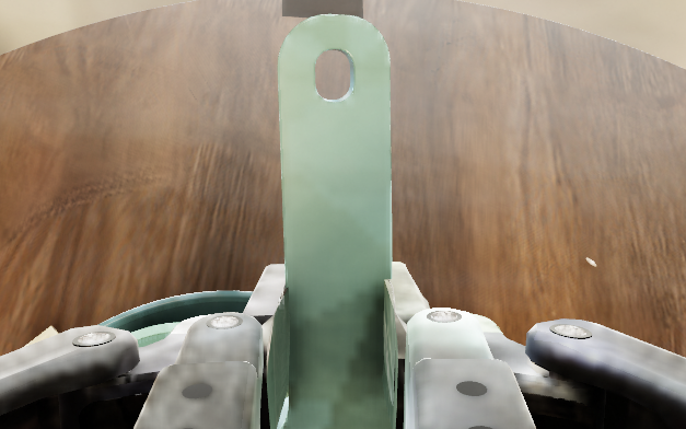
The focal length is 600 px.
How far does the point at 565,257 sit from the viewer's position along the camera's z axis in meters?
0.299

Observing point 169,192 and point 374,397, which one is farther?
point 169,192

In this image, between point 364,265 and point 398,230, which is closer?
point 364,265

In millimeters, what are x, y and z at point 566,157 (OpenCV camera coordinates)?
(120, -31, 323)

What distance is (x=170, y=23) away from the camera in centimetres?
36.0

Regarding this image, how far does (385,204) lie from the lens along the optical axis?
0.398 ft

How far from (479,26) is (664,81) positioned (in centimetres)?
11.0

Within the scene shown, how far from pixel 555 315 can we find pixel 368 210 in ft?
0.650

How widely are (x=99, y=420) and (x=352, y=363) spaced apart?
55 mm

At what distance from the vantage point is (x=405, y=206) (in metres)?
0.310

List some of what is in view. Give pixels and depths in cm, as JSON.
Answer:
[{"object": "teal measuring scoop", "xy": [346, 196], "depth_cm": 12.0}]

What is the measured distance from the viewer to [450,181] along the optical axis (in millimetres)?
317

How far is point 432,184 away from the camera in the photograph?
316 mm

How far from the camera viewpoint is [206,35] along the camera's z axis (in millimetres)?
356

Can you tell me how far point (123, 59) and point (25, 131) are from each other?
0.068 m

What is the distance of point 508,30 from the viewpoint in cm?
36.0

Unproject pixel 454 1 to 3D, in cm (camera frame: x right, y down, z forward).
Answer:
(6.9, -13.1, 36.9)

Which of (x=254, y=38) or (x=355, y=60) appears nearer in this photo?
(x=355, y=60)
